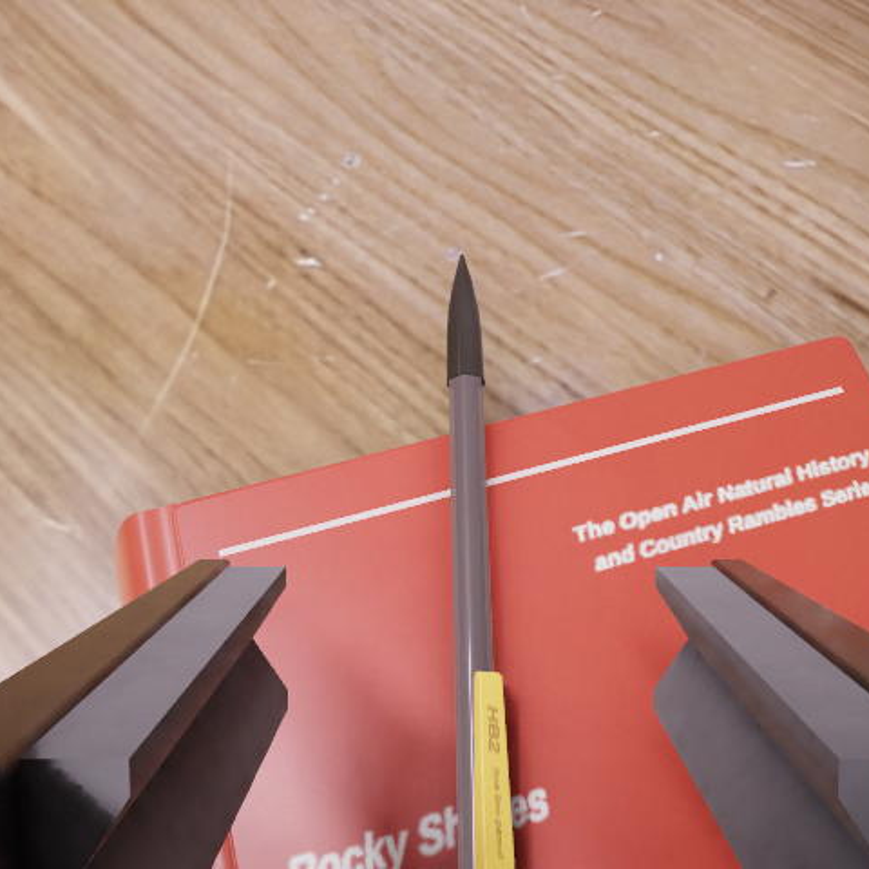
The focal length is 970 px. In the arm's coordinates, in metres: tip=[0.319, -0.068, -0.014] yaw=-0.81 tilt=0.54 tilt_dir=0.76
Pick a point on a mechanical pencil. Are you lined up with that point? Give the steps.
Mechanical pencil: pixel (475, 732)
Spot straight below the gripper: (467, 694)
Gap right in the picture ≈ 0.002 m
Gap up in the picture ≈ -0.007 m
Picture right, in the arm's axes = (cos(yaw), sin(yaw)) = (cos(-0.81), sin(-0.81)) = (0.689, -0.724)
Picture up, in the arm's axes = (-sin(yaw), cos(yaw)) = (0.724, 0.689)
Move = gap right × picture right + gap up × picture up = 0.002 × (0.689, -0.724) + (-0.007) × (0.724, 0.689) = (-0.004, -0.006) m
Target = tip + move = (0.319, -0.068) + (-0.004, -0.006) = (0.315, -0.074) m
Distance to move = √((-0.004)² + (-0.006)²) = 0.007 m
Lined up (within 0.02 m)? 0.007 < 0.02, so yes
